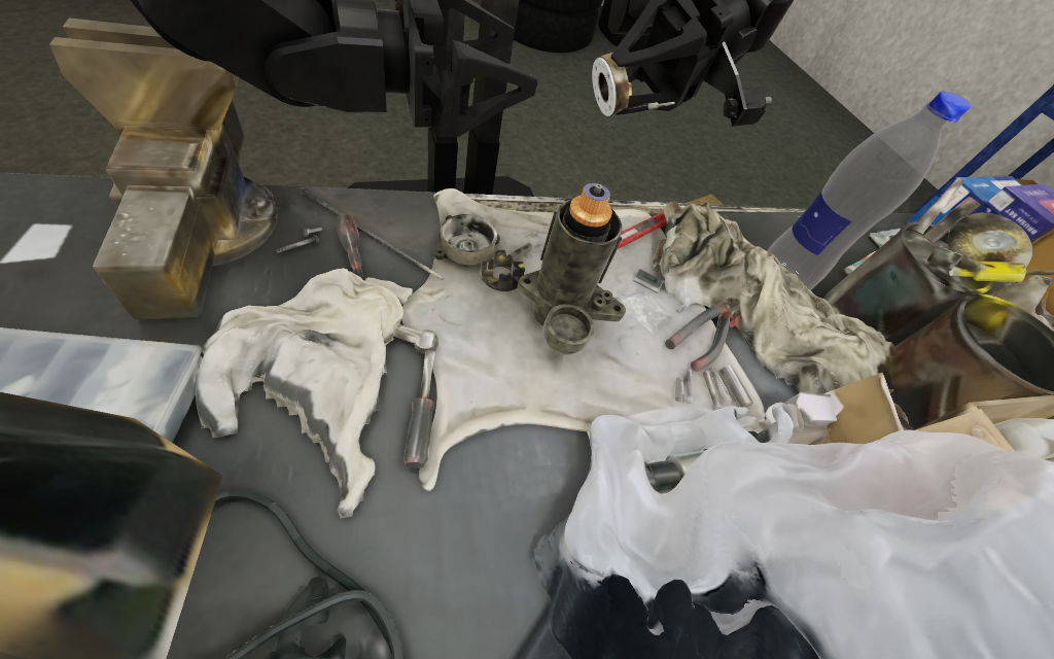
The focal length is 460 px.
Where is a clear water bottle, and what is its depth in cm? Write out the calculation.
Pixel: (838, 213)
Opposite edges: (838, 165), (887, 215)
Apparent size = sqrt((887 - 838)^2 + (215 - 165)^2) = 70 px
True size: about 7.7 cm
Distance = focal length * true size / apparent size = 460 * 7.7 / 70 = 50.6 cm
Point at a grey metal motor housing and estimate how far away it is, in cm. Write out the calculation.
Pixel: (561, 297)
Opposite edges: (567, 200), (574, 352)
Apparent size = sqrt((574 - 567)^2 + (352 - 200)^2) = 152 px
True size: about 14.8 cm
Distance = focal length * true size / apparent size = 460 * 14.8 / 152 = 44.8 cm
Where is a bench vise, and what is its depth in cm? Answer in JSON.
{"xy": [170, 249], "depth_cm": 40.0}
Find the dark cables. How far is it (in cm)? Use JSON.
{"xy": [328, 566], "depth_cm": 35.0}
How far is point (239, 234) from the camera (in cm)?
51.5
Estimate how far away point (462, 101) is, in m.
0.359
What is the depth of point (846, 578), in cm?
28.9
